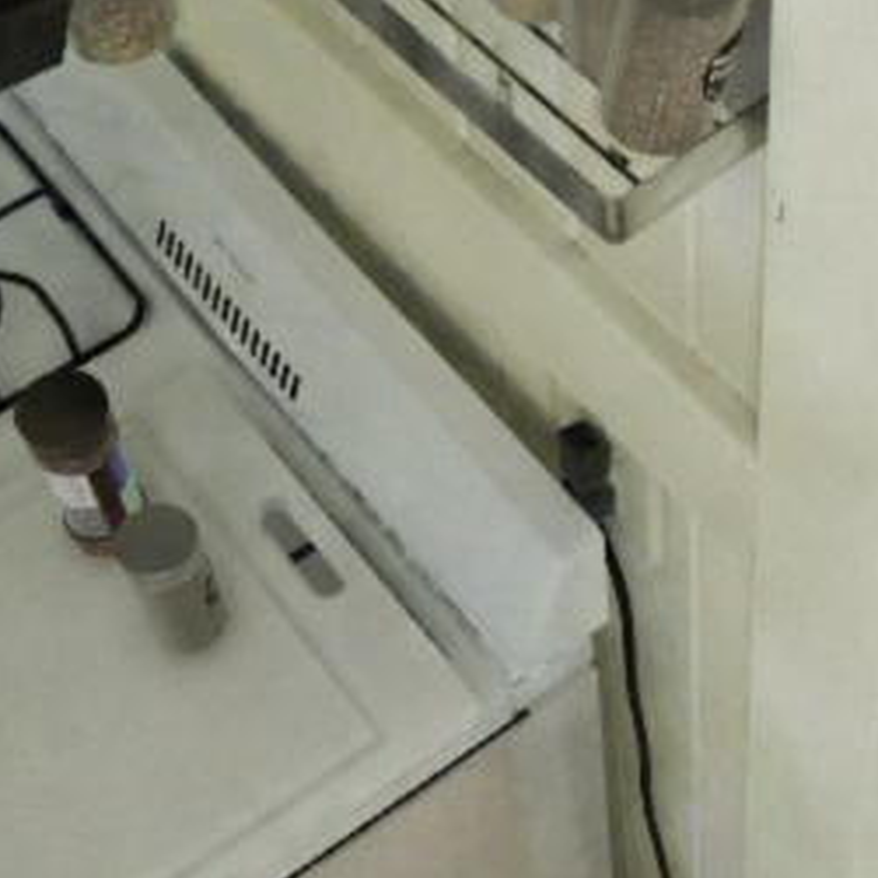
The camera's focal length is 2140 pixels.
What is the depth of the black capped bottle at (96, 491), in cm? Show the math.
True size ≈ 4.1 cm
Endpoints: (63, 507), (132, 475)
Size in pixels = √((132 - 63)² + (507 - 475)²) = 76 px
Distance = focal length × true size / size in pixels = 2140 × 4.1 / 76 = 115.4 cm
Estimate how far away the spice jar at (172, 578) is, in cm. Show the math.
True size ≈ 4.1 cm
Endpoints: (136, 595), (209, 562)
Size in pixels = √((209 - 136)² + (595 - 562)²) = 80 px
Distance = focal length × true size / size in pixels = 2140 × 4.1 / 80 = 109.7 cm
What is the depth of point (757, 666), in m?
1.088
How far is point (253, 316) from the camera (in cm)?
128.3
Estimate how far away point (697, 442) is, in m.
0.983
